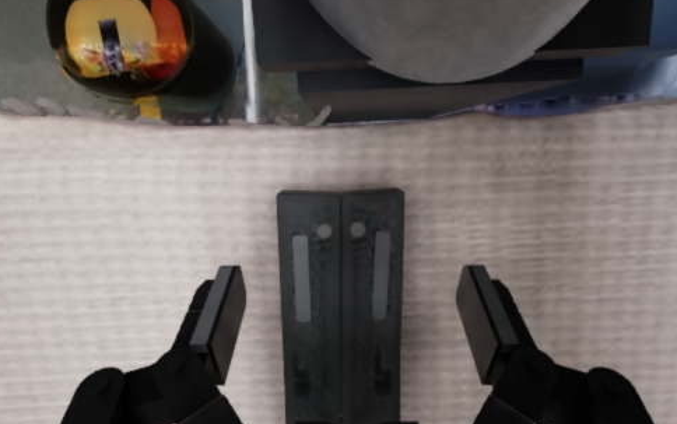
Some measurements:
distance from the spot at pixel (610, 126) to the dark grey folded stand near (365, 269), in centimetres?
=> I get 14.2 centimetres.
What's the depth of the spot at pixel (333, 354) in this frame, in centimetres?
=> Roughly 19.1 centimetres.
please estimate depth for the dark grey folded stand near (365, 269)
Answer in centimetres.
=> Roughly 18.3 centimetres.
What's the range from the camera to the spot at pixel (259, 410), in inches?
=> Roughly 8.5 inches.
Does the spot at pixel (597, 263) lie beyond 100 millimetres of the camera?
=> yes
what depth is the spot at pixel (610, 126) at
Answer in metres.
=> 0.188 metres, roughly.
